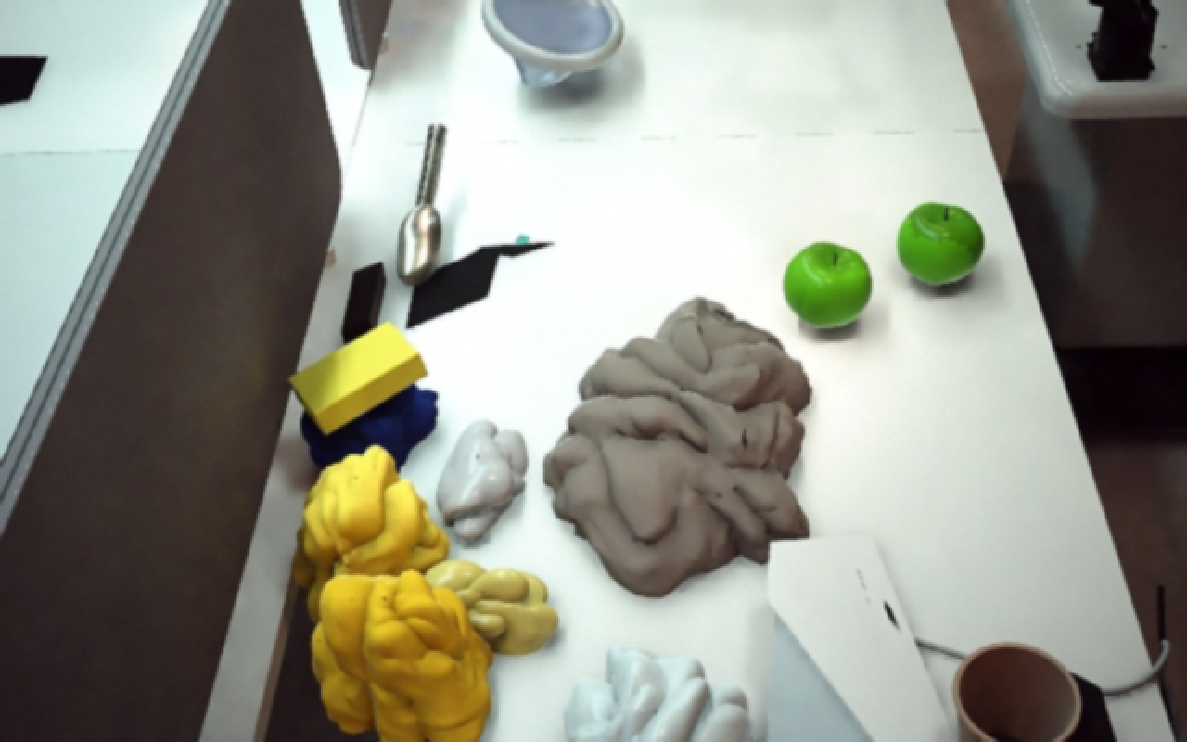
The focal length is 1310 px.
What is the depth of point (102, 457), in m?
0.788
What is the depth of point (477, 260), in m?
1.316
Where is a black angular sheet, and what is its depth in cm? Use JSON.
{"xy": [431, 297], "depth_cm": 128.0}
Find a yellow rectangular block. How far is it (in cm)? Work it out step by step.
Pixel: (384, 347)
Edges: (304, 408), (413, 345)
Size in pixels = sqrt((413 - 304)^2 + (408 - 345)^2) = 126 px
Physical size: about 10.3 cm
Depth = focal length * physical size / size in pixels = 1310 * 10.3 / 126 = 107.1 cm
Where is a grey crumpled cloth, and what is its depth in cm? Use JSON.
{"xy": [653, 488], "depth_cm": 102.3}
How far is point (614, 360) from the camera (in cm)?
111.9
